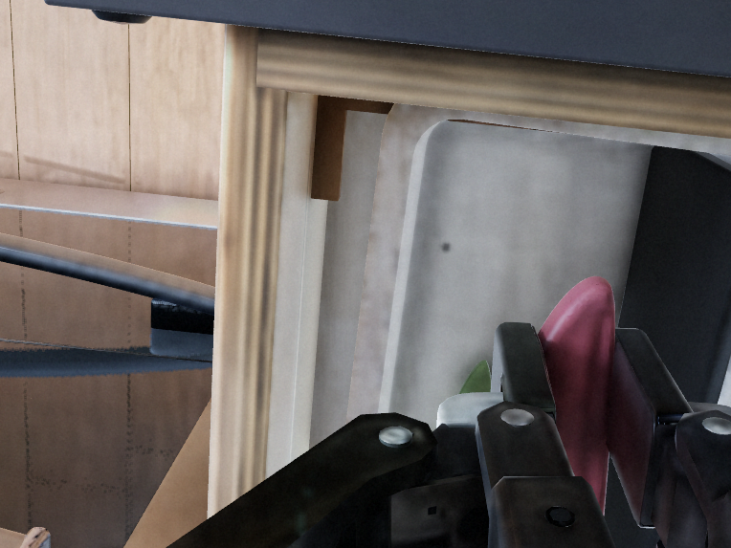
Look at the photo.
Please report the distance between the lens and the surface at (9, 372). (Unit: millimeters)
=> 499 mm
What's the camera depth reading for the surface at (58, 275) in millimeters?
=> 679 mm
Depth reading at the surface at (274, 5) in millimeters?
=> 131 mm
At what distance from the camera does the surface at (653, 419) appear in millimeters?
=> 131 mm
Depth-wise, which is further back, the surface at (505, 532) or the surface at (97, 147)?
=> The surface at (97, 147)
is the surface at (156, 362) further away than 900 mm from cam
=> No
